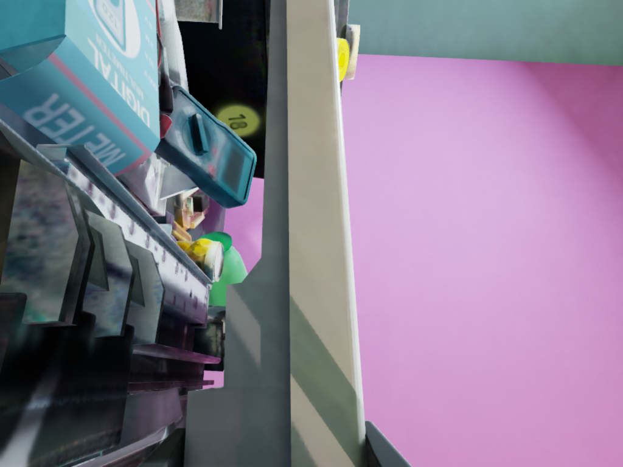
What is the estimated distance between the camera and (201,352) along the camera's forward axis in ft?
1.880

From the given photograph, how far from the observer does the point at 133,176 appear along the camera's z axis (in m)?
0.401

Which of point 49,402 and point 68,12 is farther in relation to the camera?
point 68,12

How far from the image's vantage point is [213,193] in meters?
0.413

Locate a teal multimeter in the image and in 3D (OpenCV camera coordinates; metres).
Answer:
[196,130], at (-0.108, -0.096, 0.387)

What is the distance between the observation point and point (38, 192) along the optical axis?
0.392 ft

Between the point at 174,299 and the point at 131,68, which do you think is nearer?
the point at 131,68

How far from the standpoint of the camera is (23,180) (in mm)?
120

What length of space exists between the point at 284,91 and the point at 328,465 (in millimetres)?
104

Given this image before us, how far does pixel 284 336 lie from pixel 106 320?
7.7cm

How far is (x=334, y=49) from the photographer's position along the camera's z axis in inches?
5.15

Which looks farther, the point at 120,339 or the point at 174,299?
the point at 174,299

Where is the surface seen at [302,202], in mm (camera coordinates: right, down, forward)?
(-2, -8, 112)

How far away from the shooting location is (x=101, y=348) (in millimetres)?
150

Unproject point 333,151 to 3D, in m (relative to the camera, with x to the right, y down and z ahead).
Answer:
(0.006, -0.023, 0.118)

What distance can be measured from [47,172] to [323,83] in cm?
8.6

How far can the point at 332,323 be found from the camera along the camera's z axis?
0.335ft

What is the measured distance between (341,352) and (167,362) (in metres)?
0.297
